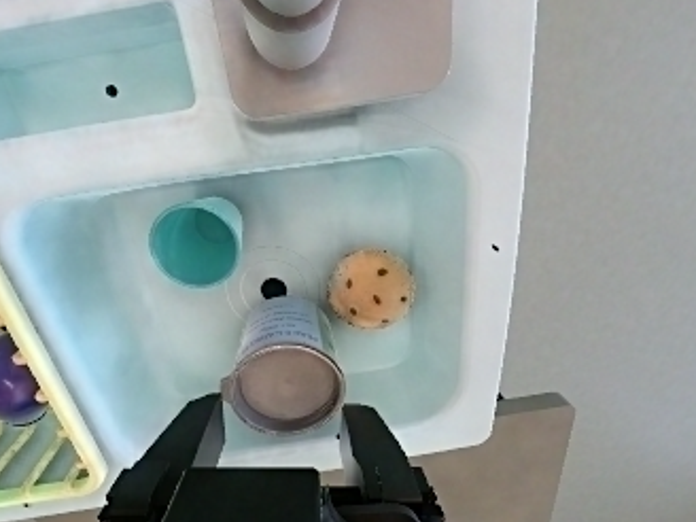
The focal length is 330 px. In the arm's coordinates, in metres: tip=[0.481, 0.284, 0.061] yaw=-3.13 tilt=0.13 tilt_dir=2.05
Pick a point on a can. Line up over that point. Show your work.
Can: at (262, 327)
Going straight down, the gripper lands at: (282, 357)
Gap right in the image ≈ -0.012 m
Gap up in the image ≈ 0.009 m
Image right, in the arm's axes = (cos(yaw), sin(yaw)) = (cos(-3.13), sin(-3.13)) = (-1.000, -0.012)
Image up, in the arm's axes = (-sin(yaw), cos(yaw)) = (0.012, -1.000)
Move = gap right × image right + gap up × image up = -0.012 × (-1.000, -0.012) + 0.009 × (0.012, -1.000) = (0.012, -0.009) m
Target = tip + move = (0.481, 0.284) + (0.012, -0.009) = (0.493, 0.275) m
Length of the move = √(0.012² + (-0.009)²) = 0.015 m
Lined up already (within 0.02 m)? 0.015 < 0.02, so yes
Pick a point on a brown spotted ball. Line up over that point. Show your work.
Brown spotted ball: at (357, 300)
Going straight down, the gripper lands at: (282, 357)
Gap right in the image ≈ 0.045 m
Gap up in the image ≈ 0.021 m
Image right, in the arm's axes = (cos(yaw), sin(yaw)) = (cos(-3.13), sin(-3.13)) = (-1.000, -0.012)
Image up, in the arm's axes = (-sin(yaw), cos(yaw)) = (0.012, -1.000)
Move = gap right × image right + gap up × image up = 0.045 × (-1.000, -0.012) + 0.021 × (0.012, -1.000) = (-0.045, -0.022) m
Target = tip + move = (0.481, 0.284) + (-0.045, -0.022) = (0.436, 0.262) m
Length of the move = √((-0.045)² + (-0.022)²) = 0.050 m
Lined up already (within 0.02 m)? 0.050 ≥ 0.02, so no
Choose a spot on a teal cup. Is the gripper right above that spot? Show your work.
Teal cup: at (202, 234)
Going straight down, the gripper lands at: (282, 357)
Gap right in the image ≈ -0.048 m
Gap up in the image ≈ 0.056 m
Image right, in the arm's axes = (cos(yaw), sin(yaw)) = (cos(-3.13), sin(-3.13)) = (-1.000, -0.012)
Image up, in the arm's axes = (-sin(yaw), cos(yaw)) = (0.012, -1.000)
Move = gap right × image right + gap up × image up = -0.048 × (-1.000, -0.012) + 0.056 × (0.012, -1.000) = (0.049, -0.055) m
Target = tip + move = (0.481, 0.284) + (0.049, -0.055) = (0.530, 0.229) m
Length of the move = √(0.049² + (-0.055)²) = 0.074 m
Lined up (within 0.02 m)? 0.074 ≥ 0.02, so no
